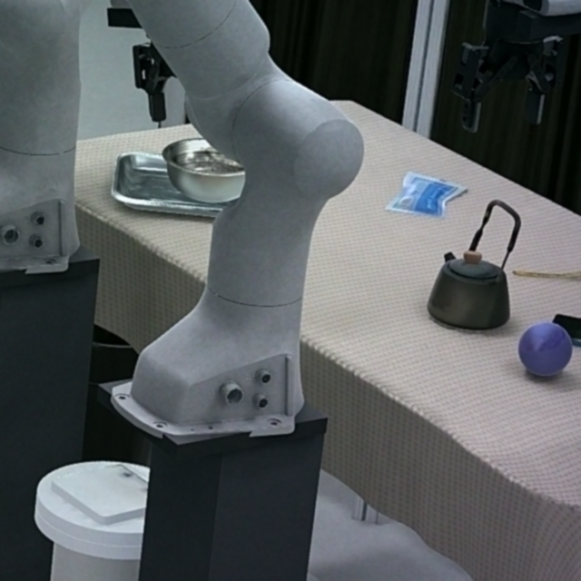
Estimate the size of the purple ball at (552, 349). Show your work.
Real size ≈ 6.4 cm
Opposite edges: (518, 349), (572, 349)
Apparent size = 572 − 518 = 54 px
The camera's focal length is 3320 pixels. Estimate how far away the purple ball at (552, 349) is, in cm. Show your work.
Depth = focal length × real size / apparent size = 3320 × 6.4 / 54 = 393.5 cm
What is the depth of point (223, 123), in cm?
364.5
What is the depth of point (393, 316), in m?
4.098
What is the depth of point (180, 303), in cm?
421.4
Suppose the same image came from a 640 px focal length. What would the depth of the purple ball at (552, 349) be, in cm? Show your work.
Depth = focal length × real size / apparent size = 640 × 6.4 / 54 = 75.9 cm
